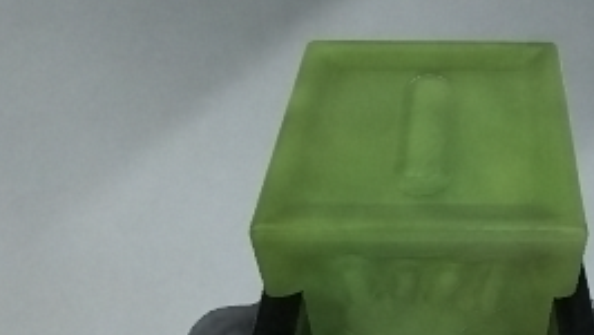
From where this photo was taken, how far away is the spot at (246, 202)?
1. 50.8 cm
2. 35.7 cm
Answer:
2.
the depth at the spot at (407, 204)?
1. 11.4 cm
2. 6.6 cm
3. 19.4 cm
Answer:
1.
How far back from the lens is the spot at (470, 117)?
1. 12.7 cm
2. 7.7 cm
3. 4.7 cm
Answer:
1.
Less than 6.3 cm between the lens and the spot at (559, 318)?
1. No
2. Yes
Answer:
1.
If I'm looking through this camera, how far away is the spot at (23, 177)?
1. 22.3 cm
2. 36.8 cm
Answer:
2.
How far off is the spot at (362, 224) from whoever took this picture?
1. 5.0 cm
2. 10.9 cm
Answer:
2.
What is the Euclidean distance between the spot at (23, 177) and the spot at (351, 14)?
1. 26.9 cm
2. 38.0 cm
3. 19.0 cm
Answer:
3.
